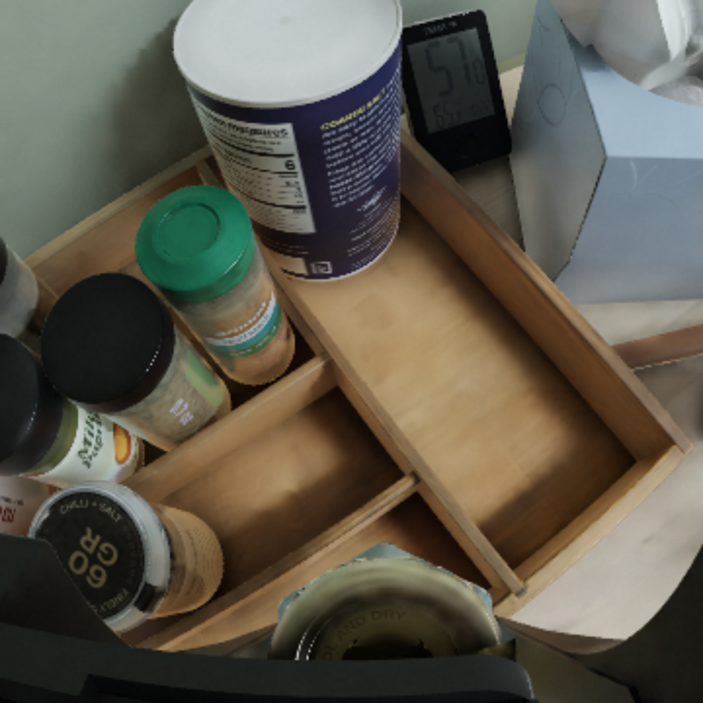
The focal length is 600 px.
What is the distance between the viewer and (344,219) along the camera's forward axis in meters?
0.261

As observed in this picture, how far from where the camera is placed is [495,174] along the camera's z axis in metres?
0.342

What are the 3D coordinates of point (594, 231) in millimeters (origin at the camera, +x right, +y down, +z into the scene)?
(102, -48, 234)

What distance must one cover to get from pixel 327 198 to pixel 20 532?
20.8cm

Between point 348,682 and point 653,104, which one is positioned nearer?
point 348,682

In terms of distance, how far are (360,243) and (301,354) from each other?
6.3 cm

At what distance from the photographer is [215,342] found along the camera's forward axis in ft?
0.783

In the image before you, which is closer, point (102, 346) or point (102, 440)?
point (102, 346)

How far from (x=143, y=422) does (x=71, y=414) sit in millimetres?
29

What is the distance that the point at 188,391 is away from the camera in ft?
0.756

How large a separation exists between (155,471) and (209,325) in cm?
7.4

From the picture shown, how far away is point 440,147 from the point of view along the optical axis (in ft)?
1.066

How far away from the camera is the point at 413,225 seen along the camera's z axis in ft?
1.061

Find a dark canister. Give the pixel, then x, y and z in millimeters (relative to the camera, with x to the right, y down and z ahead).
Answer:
(311,174), at (-16, -68, 224)

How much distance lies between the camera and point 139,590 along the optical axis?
0.607 ft

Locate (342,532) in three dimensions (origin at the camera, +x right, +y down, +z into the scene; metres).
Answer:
(-0.004, 0.073, 0.235)

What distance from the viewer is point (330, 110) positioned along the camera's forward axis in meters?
0.192

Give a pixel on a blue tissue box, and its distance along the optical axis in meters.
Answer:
[600,161], 0.196 meters
